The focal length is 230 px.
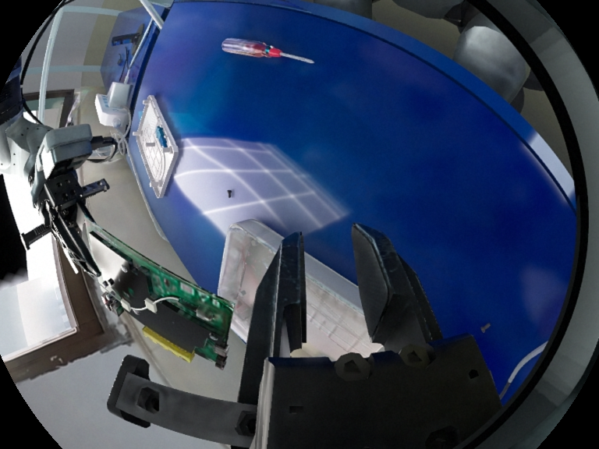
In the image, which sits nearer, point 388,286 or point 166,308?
point 388,286

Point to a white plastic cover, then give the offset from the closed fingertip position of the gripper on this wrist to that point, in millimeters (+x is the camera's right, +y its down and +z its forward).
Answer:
(154, 123), offset (-251, -169, 181)

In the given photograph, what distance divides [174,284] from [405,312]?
143 mm

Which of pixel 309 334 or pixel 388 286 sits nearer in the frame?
pixel 388 286

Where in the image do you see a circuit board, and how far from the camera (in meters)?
(169, 321), 0.150 meters

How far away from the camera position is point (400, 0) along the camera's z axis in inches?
6.06

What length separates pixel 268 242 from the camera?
19.0cm

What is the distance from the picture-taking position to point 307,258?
187 millimetres

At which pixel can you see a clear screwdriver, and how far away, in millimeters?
(235, 43), 169 millimeters

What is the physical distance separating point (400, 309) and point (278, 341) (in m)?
0.04

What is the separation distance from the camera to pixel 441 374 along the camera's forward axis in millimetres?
22

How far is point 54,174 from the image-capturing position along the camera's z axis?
0.10 m

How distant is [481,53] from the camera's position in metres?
0.13

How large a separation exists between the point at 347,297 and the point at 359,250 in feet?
0.27

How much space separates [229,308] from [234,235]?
0.10 m

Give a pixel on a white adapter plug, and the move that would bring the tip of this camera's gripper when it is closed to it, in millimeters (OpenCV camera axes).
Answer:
(122, 99), offset (-464, -322, 275)

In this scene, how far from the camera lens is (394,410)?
0.02 m

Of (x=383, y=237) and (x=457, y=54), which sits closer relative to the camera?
(x=383, y=237)

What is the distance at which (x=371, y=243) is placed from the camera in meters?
0.07

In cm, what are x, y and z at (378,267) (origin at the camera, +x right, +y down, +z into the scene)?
(2.5, 1.3, 6.6)

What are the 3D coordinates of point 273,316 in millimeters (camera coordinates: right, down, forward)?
(-7, 25, 58)
